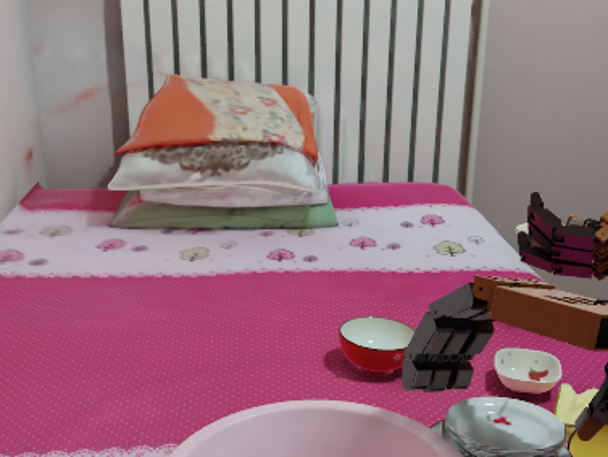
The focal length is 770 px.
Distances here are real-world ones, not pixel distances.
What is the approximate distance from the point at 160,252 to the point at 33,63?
0.885 meters

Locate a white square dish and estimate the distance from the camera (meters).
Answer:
(521, 370), 1.298 meters

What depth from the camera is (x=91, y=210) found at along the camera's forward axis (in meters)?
2.129

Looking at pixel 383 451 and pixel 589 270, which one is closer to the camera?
pixel 383 451

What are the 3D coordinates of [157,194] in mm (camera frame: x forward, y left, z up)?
(1976, 377, 87)

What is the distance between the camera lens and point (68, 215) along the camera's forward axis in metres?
2.077

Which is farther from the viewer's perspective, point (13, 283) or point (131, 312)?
point (13, 283)

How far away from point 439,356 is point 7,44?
1.624 meters

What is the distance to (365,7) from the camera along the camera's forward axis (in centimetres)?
231.6

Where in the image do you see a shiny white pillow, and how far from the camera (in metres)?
(220,167), 1.915 metres

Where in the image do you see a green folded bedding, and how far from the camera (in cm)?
(315,215), 204.4 cm

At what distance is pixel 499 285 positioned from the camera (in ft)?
2.702

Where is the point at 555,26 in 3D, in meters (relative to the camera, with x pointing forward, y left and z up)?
(2.475, -0.787, 0.630)

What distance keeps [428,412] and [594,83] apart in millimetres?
1719

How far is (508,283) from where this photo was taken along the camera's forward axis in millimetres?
833

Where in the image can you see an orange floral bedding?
(233,113)

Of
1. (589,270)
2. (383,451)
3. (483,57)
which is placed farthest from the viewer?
(483,57)

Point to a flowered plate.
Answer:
[497, 430]

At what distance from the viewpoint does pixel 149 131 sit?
6.483ft

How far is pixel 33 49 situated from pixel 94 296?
1091 millimetres

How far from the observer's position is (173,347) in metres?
1.376

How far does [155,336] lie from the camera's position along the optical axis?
1.416 meters
